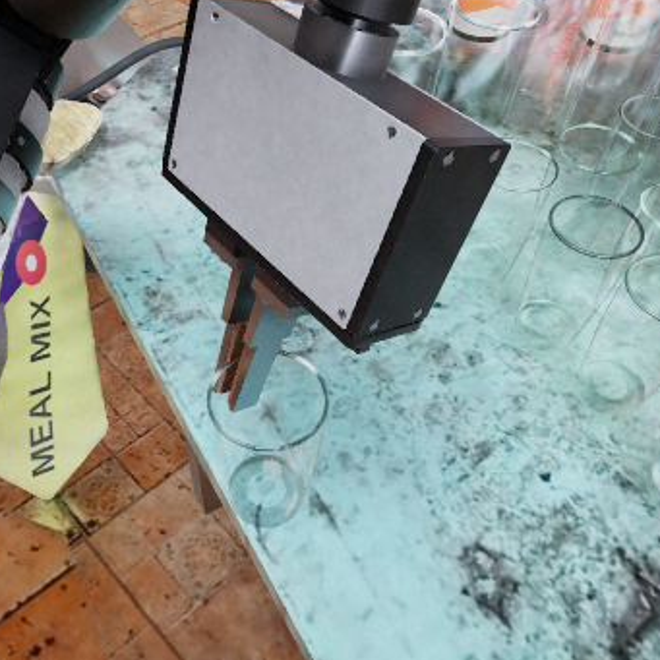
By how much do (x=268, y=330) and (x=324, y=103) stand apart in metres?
0.113

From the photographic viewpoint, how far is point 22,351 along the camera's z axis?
75.5cm

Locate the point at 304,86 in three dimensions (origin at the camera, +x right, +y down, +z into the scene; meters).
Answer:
(-0.009, -0.088, 0.252)

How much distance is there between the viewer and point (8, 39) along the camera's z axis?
1.211 feet

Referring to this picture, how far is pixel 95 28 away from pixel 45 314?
0.476m

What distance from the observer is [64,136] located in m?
0.622

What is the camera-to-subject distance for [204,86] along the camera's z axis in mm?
294

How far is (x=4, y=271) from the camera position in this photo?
2.250 feet

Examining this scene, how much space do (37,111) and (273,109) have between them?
0.209 meters

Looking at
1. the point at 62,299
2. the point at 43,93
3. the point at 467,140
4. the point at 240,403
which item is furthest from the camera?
the point at 62,299

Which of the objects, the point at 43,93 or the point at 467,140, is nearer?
the point at 467,140

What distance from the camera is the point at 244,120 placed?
27.9 centimetres

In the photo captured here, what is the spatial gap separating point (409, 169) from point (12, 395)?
28.03 inches

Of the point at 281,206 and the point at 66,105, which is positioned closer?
the point at 281,206

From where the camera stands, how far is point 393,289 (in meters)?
0.255

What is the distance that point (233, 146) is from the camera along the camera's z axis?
0.288 m

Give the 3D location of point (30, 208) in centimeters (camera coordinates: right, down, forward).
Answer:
(-30.6, -12.4, 68.8)

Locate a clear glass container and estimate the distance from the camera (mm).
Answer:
(568,297), 479 mm
